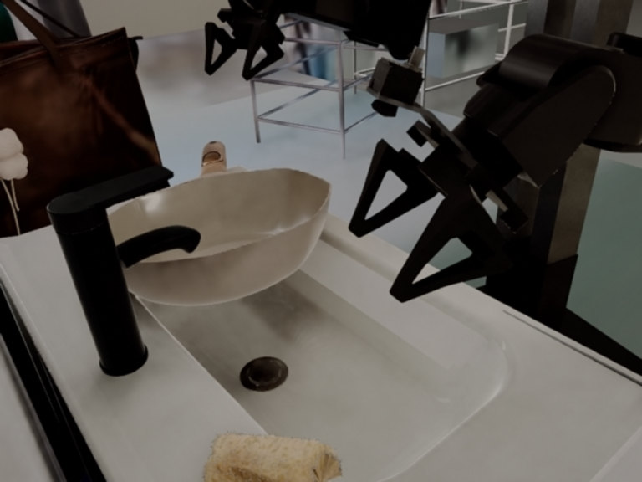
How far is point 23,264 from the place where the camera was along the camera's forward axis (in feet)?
2.261

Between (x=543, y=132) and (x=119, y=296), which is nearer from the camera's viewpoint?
(x=543, y=132)

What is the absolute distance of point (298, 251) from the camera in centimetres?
60.1

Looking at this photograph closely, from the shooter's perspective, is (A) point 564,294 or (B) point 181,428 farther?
(A) point 564,294

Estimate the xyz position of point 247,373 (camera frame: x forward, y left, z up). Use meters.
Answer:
(0.669, 0.092, -0.165)

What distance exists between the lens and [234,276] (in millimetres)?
567

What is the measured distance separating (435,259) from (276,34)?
1.396 m

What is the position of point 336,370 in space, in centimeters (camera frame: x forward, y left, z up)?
(66.6, -1.9, -16.0)

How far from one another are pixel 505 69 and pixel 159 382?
1.303 feet

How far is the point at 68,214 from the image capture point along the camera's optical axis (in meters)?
0.421

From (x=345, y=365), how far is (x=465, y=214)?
391mm

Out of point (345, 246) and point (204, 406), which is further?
point (345, 246)

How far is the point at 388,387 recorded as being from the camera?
0.636m

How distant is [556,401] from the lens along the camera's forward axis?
1.509ft

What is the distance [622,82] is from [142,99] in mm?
813

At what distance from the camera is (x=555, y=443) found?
16.66 inches

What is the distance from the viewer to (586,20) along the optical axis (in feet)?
2.578
